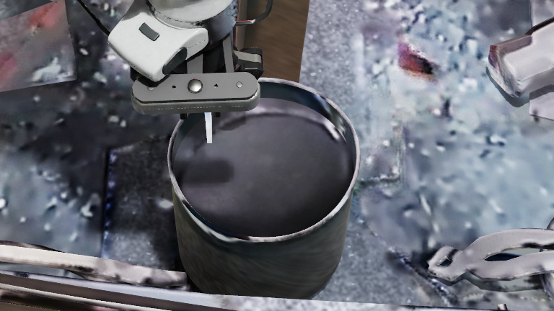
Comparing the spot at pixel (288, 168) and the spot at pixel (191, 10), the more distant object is the spot at pixel (288, 168).
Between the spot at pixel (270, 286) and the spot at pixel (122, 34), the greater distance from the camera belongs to the spot at pixel (270, 286).
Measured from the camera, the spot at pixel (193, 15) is 147 cm away.
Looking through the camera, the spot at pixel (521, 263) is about 180 cm away.
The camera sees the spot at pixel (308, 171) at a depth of 173 cm.
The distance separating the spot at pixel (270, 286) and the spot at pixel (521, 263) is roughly 29 cm.
